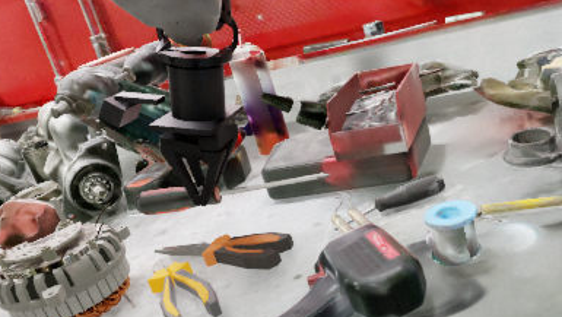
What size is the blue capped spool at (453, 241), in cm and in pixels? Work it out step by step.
Actual size ≈ 6.1 cm
Edge pixels: (448, 201), (456, 265)
Size in the image = √((456 - 448)² + (265 - 201)²) = 64 px
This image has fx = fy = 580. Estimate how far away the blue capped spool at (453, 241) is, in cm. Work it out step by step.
Depth = focal length × actual size / size in the image = 580 × 6.1 / 64 = 55.3 cm
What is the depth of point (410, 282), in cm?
46.2
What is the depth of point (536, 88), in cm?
82.9
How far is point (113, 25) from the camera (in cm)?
110.9
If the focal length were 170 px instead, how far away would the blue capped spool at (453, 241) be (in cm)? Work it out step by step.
Depth = focal length × actual size / size in the image = 170 × 6.1 / 64 = 16.2 cm
